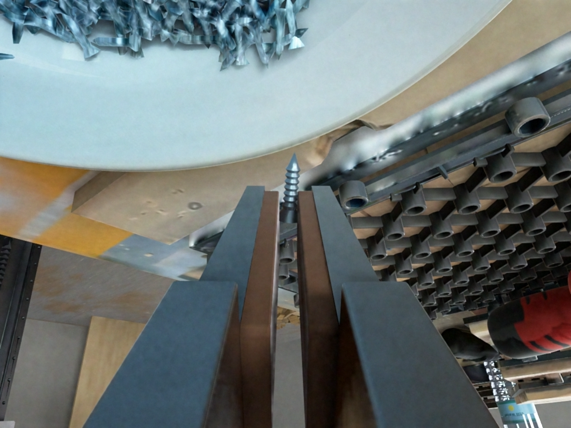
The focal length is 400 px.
sensor-to-silver screw at (x=291, y=213) distance - 8.0cm
the spot at (x=501, y=349) depth from viewpoint - 37.5cm
depth to the spot at (x=484, y=354) - 66.7cm
the spot at (x=125, y=80) depth estimate - 12.4cm
